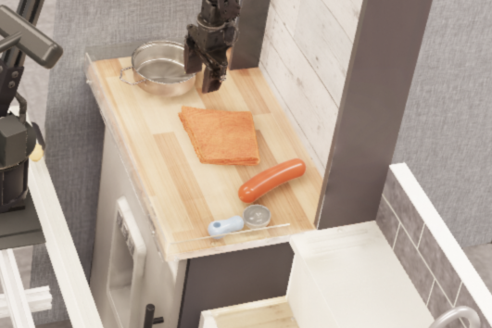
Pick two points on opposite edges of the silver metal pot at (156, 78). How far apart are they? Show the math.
Real span ≈ 10.0 cm
Edges: (132, 54), (194, 81)
Apparent span = √((194 - 132)² + (81 - 54)²) = 68 px
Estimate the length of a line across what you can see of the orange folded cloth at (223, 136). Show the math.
Real span ≈ 9.5 cm
Edges: (188, 134), (256, 139)
Apparent span = √((256 - 188)² + (139 - 134)²) = 68 px
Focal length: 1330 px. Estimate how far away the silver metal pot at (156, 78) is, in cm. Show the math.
Distance = focal length · real span / apparent span = 1330 · 10.0 / 68 = 195.6 cm
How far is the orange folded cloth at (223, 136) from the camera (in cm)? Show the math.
Distance = focal length · real span / apparent span = 1330 · 9.5 / 68 = 185.8 cm
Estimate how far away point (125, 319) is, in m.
1.933
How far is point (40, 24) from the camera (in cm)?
301.1
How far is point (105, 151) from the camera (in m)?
1.968
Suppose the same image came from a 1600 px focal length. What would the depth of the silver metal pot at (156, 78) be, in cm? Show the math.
Distance = focal length · real span / apparent span = 1600 · 10.0 / 68 = 235.3 cm
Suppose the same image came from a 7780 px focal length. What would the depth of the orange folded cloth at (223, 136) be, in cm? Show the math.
Distance = focal length · real span / apparent span = 7780 · 9.5 / 68 = 1086.9 cm
